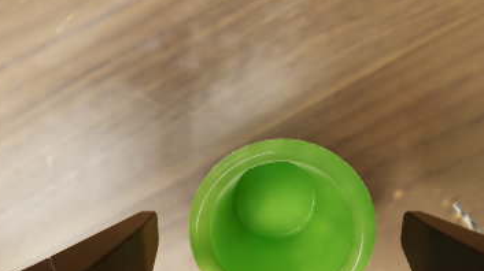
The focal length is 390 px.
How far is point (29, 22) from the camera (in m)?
0.127
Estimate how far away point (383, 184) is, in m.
0.136
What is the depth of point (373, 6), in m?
0.126
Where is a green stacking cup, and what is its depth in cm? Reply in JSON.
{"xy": [281, 234], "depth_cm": 13.6}
